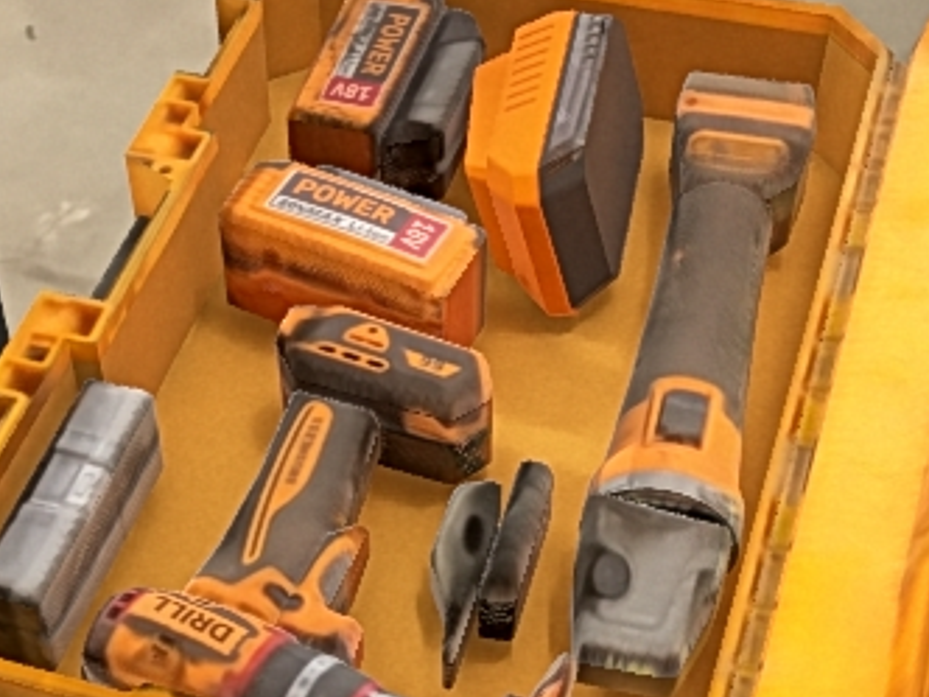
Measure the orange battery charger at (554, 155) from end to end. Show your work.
True size ≈ 15.2 cm
Edges: (554, 14), (554, 316)
Apparent size = 316 - 14 = 302 px
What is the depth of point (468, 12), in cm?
102.6
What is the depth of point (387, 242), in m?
0.90
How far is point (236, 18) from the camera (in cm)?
102.6
